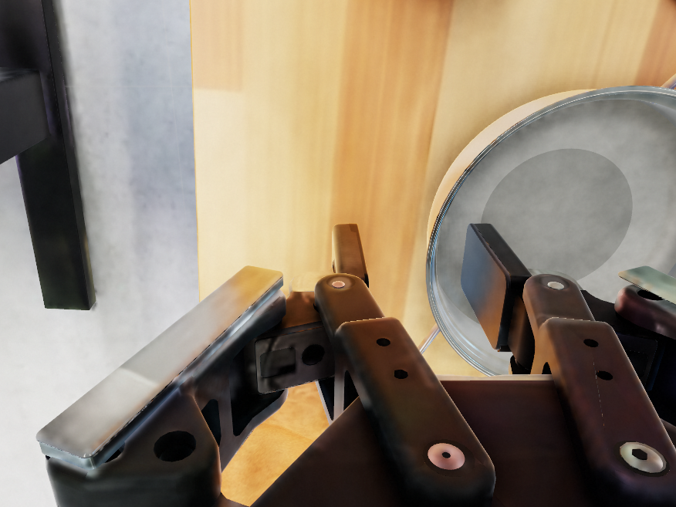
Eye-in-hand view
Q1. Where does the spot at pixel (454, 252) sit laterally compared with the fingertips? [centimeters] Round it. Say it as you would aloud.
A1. Right: two centimetres

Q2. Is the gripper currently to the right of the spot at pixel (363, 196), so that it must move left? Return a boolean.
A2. True

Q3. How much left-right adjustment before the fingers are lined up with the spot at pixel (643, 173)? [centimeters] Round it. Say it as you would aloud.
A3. Right: eight centimetres

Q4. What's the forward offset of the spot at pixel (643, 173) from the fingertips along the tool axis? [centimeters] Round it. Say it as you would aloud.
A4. Two centimetres

